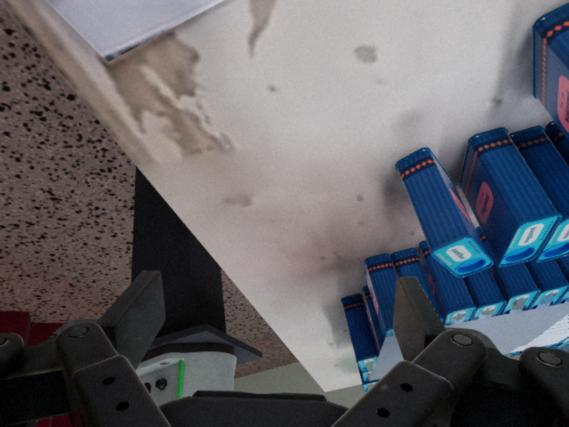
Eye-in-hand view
Query: The point at (559, 236): how far in front of the fingers, along the direction the hand points?
A. 18.6 cm
B. 9.7 cm
Result: A.
Query: The point at (540, 73): how far in front of the fingers, along the direction the hand points?
A. 27.1 cm
B. 17.5 cm
C. 11.3 cm
D. 41.8 cm
Result: B.
Query: The point at (489, 279): how far in front of the fingers, along the direction the hand points?
A. 19.7 cm
B. 68.9 cm
C. 45.4 cm
D. 29.9 cm
Result: D.
Query: To get my fingers lined up with the point at (540, 73), which way and how far do I move sideways?
A. 17.7 cm to the left
B. 17.7 cm to the right
Result: B.
